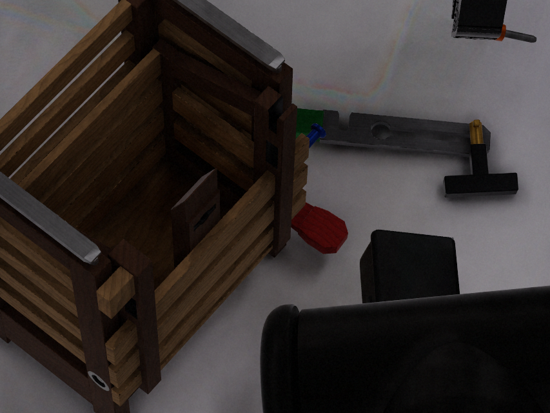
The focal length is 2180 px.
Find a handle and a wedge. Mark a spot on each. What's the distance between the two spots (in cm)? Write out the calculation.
Handle: at (493, 186), depth ≈ 135.6 cm
Wedge: at (307, 224), depth ≈ 131.1 cm
Difference in the image plane ≈ 11.8 cm
Depth difference = 135.6 - 131.1 = 4.5 cm
Total distance = sqrt(difference in the image plane^2 + depth difference^2) = sqrt(11.8^2 + 4.5^2) = 12.6 cm
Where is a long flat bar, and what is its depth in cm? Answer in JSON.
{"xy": [362, 124], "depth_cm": 137.7}
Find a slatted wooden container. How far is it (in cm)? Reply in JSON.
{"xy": [160, 290], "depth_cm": 117.0}
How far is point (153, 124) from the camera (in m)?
1.255
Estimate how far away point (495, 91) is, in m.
1.400
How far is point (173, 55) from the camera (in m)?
1.197
